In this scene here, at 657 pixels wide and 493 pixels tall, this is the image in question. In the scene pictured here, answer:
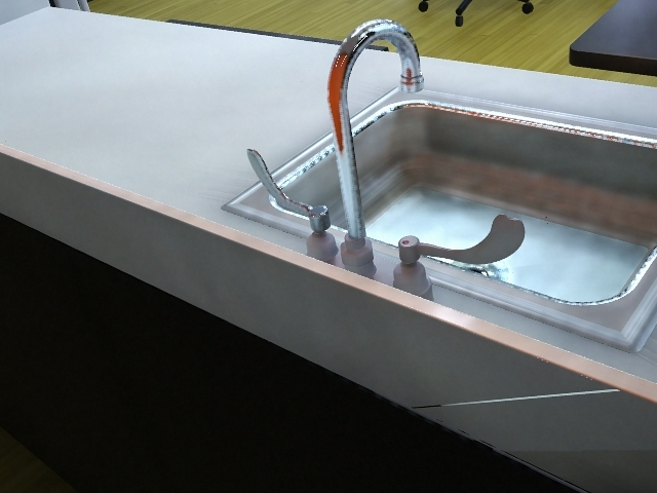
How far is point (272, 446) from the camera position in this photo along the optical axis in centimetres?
75.5

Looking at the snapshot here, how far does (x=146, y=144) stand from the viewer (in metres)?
1.017

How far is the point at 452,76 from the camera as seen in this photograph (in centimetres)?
105.0

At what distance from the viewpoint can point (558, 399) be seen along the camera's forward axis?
1.432 ft

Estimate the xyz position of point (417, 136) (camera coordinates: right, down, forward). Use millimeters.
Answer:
(128, -159, 1021)

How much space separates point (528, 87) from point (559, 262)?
0.277 meters

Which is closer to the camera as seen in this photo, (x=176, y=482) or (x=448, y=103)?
(x=448, y=103)

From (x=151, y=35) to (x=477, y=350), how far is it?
3.922ft

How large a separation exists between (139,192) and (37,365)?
49.9cm

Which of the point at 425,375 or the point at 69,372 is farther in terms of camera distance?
the point at 69,372

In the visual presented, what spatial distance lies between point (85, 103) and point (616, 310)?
3.035 ft

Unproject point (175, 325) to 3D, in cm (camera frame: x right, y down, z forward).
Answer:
(-16.2, 8.3, 74.8)

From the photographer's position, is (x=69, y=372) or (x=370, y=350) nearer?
(x=370, y=350)

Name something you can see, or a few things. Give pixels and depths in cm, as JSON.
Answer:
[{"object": "faucet spout", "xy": [336, 96], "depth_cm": 55.6}, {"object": "faucet handle", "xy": [323, 224], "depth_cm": 66.9}]

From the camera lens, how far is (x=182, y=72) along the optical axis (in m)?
1.240

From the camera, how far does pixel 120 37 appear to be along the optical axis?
146.7cm

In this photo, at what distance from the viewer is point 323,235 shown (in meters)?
0.678

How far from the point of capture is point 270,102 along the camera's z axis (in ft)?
3.523
